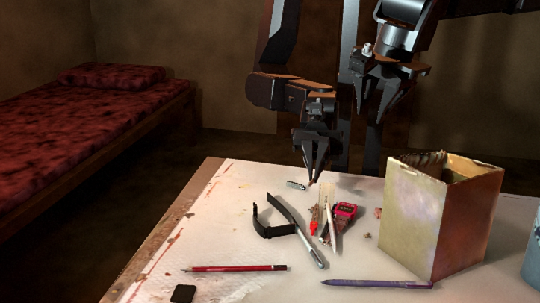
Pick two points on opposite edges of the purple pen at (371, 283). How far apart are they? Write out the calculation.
Real size ≈ 12.3 cm
Opposite edges: (320, 282), (405, 284)
Apparent size = sqrt((405 - 320)^2 + (284 - 282)^2) = 85 px
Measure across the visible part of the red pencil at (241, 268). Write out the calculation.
Real size ≈ 16.7 cm
Opposite edges: (180, 270), (286, 267)
Apparent size = sqrt((286 - 180)^2 + (270 - 267)^2) = 106 px
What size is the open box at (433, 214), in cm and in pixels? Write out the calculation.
Real size ≈ 21.0 cm
Opposite edges: (419, 278), (448, 153)
Apparent size = sqrt((448 - 419)^2 + (278 - 153)^2) = 128 px
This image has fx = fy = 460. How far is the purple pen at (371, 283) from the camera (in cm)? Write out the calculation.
Distance = focal length * real size / apparent size = 460 * 12.3 / 85 = 66.6 cm
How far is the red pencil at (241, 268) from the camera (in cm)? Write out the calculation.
Distance = focal length * real size / apparent size = 460 * 16.7 / 106 = 72.5 cm
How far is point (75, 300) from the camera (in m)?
1.719
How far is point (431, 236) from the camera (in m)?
0.658
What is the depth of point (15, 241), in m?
2.080
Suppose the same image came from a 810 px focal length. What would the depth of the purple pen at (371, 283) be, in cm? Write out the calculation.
Distance = focal length * real size / apparent size = 810 * 12.3 / 85 = 117.2 cm
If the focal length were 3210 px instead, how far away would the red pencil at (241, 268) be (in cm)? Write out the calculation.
Distance = focal length * real size / apparent size = 3210 * 16.7 / 106 = 505.7 cm
